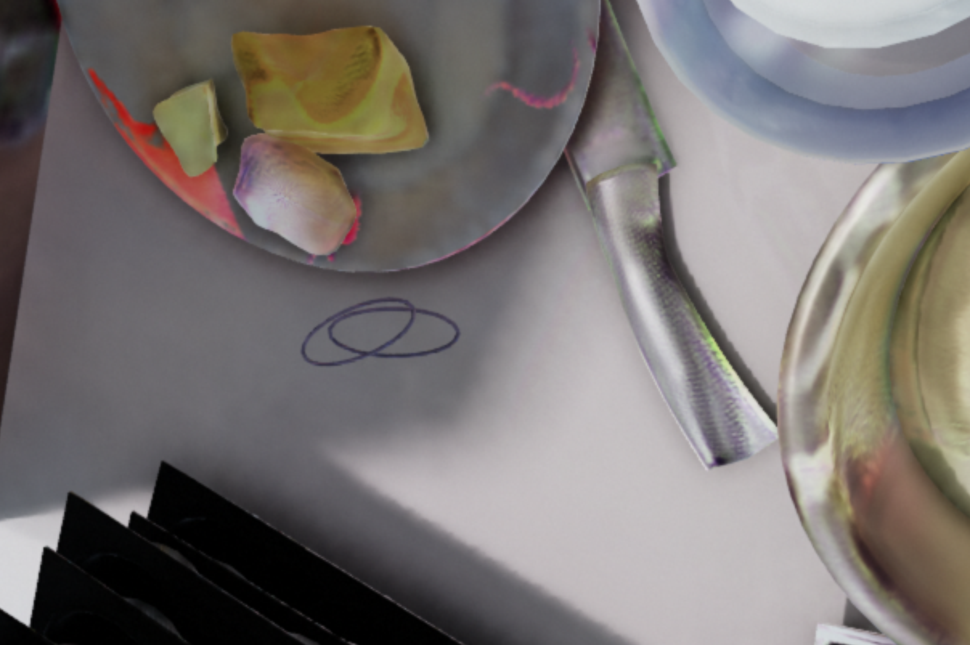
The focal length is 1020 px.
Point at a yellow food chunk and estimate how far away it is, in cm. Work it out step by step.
Pixel: (288, 85)
Edges: (245, 94), (414, 88)
Apparent size = sqrt((414 - 245)**2 + (94 - 88)**2) = 169 px
Actual size ~ 6.4 cm
Distance = focal length * actual size / apparent size = 1020 * 6.4 / 169 = 38.6 cm
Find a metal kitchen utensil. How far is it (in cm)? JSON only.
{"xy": [620, 182], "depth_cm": 37.3}
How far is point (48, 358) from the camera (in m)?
0.552
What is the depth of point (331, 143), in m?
0.403
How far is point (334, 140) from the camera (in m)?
0.399
